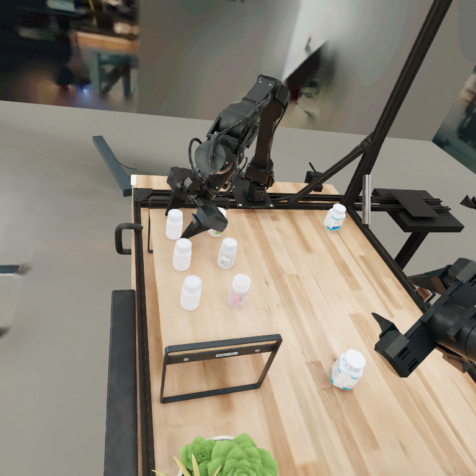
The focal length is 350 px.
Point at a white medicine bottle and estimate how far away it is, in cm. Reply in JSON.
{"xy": [330, 224], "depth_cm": 114.8}
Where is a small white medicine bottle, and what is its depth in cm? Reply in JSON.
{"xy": [173, 229], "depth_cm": 74.3}
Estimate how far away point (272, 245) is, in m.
1.048
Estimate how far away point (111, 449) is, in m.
0.562
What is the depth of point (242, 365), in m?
0.731
